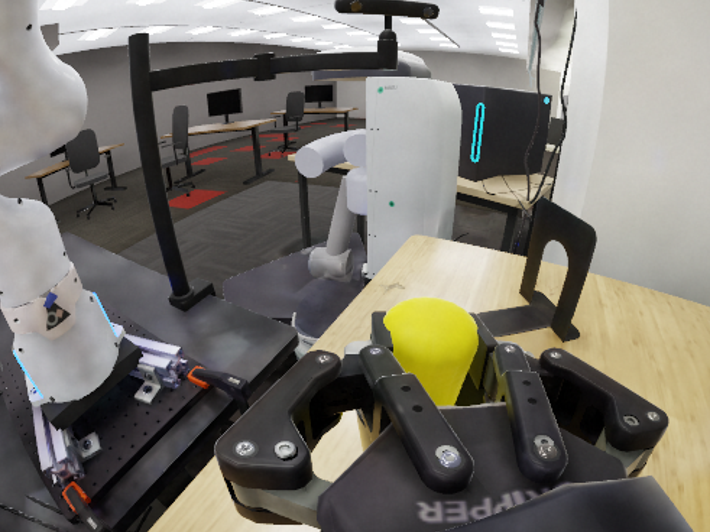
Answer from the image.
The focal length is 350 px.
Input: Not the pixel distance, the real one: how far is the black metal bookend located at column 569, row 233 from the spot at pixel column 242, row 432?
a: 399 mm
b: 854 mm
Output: a
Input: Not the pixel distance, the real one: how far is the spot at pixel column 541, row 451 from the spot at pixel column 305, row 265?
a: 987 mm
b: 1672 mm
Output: b
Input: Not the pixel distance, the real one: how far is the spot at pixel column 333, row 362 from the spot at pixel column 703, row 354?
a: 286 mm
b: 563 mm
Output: b
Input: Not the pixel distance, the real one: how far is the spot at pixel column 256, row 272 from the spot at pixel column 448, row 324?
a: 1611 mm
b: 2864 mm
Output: a
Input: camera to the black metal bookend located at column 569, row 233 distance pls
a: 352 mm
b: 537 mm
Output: a
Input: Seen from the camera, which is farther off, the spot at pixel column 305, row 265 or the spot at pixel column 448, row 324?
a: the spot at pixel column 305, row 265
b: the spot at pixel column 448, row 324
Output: a
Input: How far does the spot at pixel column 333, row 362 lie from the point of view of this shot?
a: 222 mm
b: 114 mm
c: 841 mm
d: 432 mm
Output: b
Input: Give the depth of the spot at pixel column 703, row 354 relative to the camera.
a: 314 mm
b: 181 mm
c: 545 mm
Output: a
